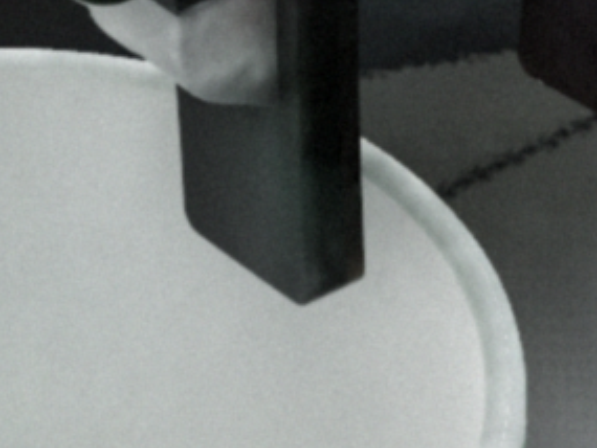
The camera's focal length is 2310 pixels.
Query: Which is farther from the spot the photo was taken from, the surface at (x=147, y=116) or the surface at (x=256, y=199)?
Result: surface at (x=147, y=116)
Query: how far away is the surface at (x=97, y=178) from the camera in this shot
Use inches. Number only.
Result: 10.8
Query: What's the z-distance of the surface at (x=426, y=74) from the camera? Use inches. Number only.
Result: 17.2
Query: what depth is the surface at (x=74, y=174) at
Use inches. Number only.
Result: 10.9
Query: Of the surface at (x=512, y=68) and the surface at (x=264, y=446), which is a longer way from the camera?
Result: surface at (x=512, y=68)
